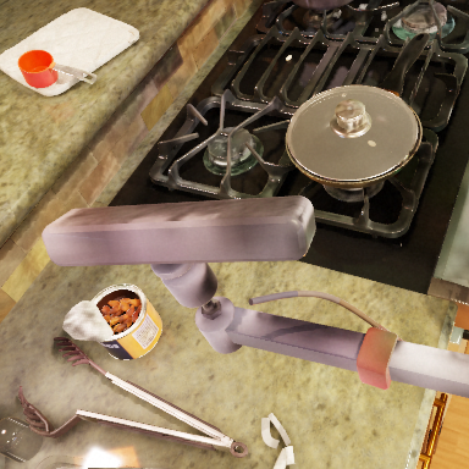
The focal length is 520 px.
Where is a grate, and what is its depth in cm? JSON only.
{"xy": [331, 58], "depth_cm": 101.4}
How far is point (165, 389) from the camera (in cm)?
67.6
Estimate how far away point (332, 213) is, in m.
0.81
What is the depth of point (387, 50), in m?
1.00
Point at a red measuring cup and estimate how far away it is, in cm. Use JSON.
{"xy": [45, 75], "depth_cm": 80.6}
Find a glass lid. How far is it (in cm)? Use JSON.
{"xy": [342, 125], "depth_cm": 73.7}
